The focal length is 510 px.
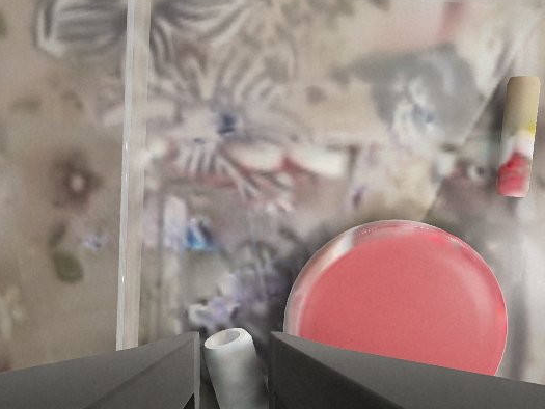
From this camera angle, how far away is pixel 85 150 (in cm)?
10.6

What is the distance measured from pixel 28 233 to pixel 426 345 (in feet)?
0.29

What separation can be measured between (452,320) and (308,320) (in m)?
0.03

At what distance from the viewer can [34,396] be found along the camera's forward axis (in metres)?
0.04

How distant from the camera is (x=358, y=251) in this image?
0.351 ft

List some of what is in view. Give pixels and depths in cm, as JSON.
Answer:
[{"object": "small beige cylinder", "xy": [523, 137], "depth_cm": 10.7}]

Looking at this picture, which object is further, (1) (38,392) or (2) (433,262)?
(2) (433,262)

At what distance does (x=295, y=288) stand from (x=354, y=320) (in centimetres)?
1.4

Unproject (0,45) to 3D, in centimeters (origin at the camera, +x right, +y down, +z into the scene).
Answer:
(-5.7, -3.4, 10.2)

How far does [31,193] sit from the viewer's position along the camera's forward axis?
10.7 centimetres

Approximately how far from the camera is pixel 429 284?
11.0cm

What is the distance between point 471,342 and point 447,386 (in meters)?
0.07

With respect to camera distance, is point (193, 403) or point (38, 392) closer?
point (38, 392)

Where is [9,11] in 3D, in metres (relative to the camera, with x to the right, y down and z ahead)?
(-0.055, -0.040, 0.101)

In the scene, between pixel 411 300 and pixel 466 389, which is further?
pixel 411 300

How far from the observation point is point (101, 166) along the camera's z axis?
10.7 cm

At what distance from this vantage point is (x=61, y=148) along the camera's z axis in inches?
4.17

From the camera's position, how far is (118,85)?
0.346ft
